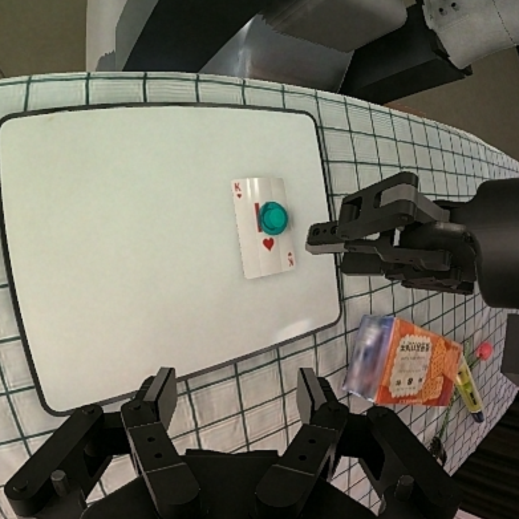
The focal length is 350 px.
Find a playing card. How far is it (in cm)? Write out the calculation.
Pixel: (262, 248)
Endpoints: (256, 177), (271, 274)
Size in the image = sqrt((271 - 256)^2 + (274 - 177)^2) = 98 px
Actual size ≈ 8.6 cm
Distance = focal length * actual size / size in the image = 350 * 8.6 / 98 = 30.7 cm
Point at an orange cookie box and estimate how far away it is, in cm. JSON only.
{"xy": [380, 365], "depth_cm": 35.3}
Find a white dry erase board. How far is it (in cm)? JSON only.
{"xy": [129, 296], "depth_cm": 25.1}
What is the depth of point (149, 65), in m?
0.506
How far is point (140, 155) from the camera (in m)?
0.248
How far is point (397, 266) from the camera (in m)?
0.248
